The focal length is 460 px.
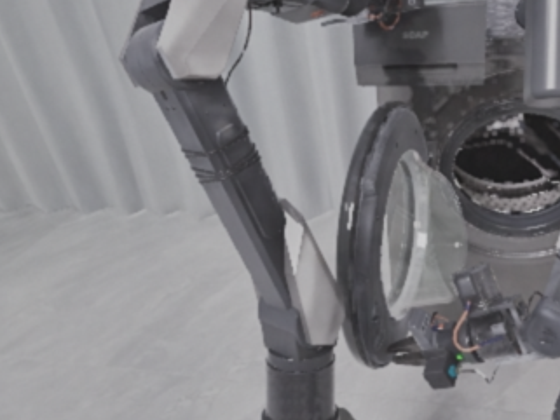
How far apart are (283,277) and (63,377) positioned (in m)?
1.101

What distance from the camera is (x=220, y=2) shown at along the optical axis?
384 mm

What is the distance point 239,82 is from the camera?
5.226ft

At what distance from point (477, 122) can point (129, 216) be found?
5.257ft

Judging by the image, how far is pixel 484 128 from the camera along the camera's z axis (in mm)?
1163

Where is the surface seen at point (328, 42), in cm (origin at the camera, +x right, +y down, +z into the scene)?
(16.3, -52.1, 137.1)

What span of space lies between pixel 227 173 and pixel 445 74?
0.448 m

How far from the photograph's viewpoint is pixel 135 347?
1.395 m

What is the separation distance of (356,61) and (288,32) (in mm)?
792

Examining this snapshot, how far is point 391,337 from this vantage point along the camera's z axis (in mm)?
762

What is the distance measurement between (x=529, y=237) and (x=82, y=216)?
184.6 centimetres

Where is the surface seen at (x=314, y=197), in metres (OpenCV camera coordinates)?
(0.153, -0.053, 1.747)

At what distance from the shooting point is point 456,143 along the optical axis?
91.7 cm

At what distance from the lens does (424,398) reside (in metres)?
1.040

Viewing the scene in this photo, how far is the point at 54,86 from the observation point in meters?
1.914

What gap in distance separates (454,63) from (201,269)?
119.6 cm

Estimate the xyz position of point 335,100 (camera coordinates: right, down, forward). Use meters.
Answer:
(0.197, -0.364, 1.461)

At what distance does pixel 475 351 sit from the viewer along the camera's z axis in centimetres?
60.6
